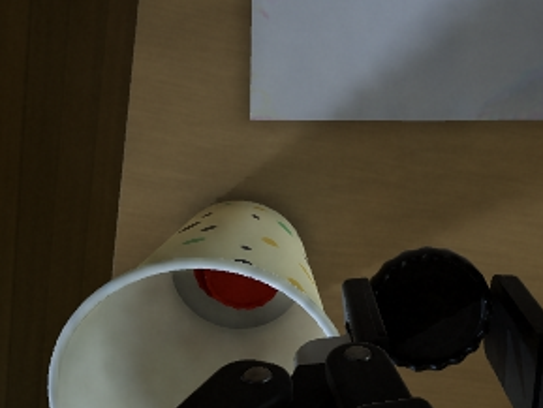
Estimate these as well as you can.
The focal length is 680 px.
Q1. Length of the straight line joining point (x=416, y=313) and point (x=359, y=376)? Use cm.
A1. 5.5

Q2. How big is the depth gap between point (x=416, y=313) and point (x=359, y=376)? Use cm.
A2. 5.0

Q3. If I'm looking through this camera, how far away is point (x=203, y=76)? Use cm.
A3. 29.1

